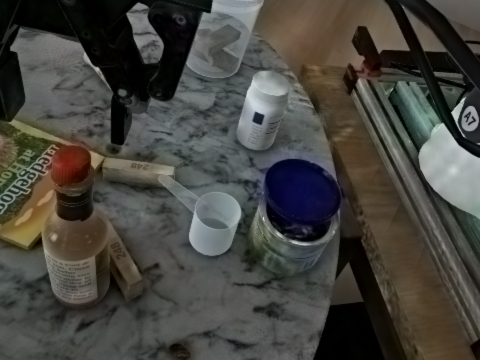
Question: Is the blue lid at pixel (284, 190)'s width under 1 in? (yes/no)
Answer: no

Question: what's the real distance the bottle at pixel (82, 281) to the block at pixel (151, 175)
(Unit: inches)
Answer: about 6.0 in

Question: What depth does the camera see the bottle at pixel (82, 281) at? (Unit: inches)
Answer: about 14.9 in

